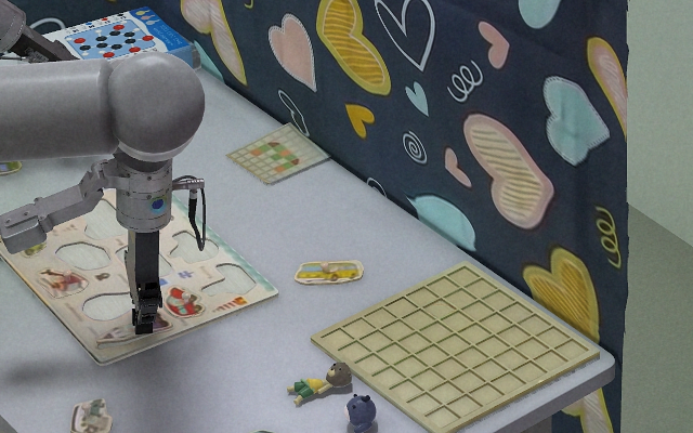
<question>In this photo, does the grid board at pixel (416, 352) lie less than 3.9 m from the point the shot was taken from?</question>
<answer>Yes</answer>
<question>In this photo, does the pattern card at pixel (259, 157) lie less than 1.4 m from the point the shot was taken from?</question>
<answer>No</answer>
<question>In this photo, does the sea animal toy at pixel (361, 405) lie less than 5 m from the point the shot was taken from?</question>
<answer>Yes</answer>
<question>In this photo, does the spot at (164, 105) lie less than 1 m from the point the shot was taken from?</question>
<answer>No</answer>
<question>In this photo, does the spot at (318, 102) lie less than 2.1 m from the point the shot was taken from?</question>
<answer>No</answer>
<question>In this photo, does the spot at (72, 274) lie less than 1.8 m from the point the shot was taken from?</question>
<answer>No</answer>
<question>Compute the depth of the spot at (259, 281) in camera coordinates. Answer in metres.</question>
<answer>2.64</answer>
